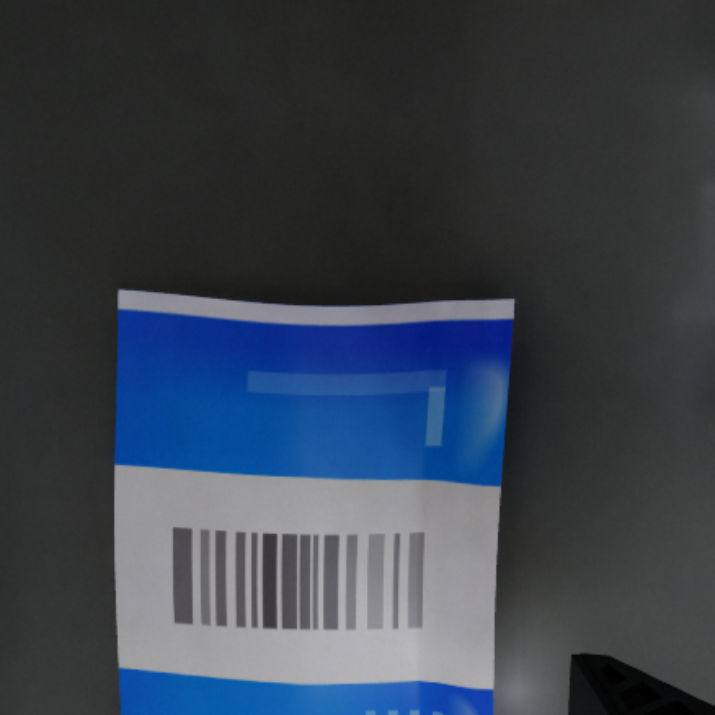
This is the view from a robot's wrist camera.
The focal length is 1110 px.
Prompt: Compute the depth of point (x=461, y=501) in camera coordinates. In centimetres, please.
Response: Around 16.3cm

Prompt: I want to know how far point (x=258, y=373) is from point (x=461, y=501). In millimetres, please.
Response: Around 35mm

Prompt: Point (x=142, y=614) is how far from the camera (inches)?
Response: Around 6.5in

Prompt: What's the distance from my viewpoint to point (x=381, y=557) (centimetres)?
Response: Around 16.5cm

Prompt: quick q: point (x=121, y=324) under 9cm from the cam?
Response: Nope

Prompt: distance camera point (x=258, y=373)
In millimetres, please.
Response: Around 159mm

